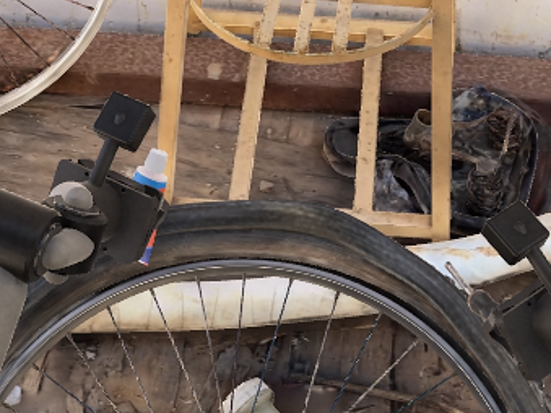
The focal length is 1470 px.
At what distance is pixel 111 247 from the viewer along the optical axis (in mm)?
1328

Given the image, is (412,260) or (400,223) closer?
(412,260)

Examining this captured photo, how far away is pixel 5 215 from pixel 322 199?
0.720 m

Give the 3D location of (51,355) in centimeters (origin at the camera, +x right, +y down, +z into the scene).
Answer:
(-25.5, 16.9, 166.1)

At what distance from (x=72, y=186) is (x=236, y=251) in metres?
0.287

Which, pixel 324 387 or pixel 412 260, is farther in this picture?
pixel 324 387

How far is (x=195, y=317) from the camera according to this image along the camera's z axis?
1.636 m

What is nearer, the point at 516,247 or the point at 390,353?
the point at 516,247

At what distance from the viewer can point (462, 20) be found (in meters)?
1.963

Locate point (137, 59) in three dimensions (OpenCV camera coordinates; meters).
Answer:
(-0.178, -0.189, 1.889)

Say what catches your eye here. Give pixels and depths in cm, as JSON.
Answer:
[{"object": "bicycle wheel", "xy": [268, 249], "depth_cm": 147.8}]

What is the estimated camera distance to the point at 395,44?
1.430 m

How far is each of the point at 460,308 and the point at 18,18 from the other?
2.829ft

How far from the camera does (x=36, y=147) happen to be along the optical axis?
186.7 cm

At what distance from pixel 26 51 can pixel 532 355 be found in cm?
89.1

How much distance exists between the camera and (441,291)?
1.446 metres

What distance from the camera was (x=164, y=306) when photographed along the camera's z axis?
163.3 cm

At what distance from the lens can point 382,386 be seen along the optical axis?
5.395 feet
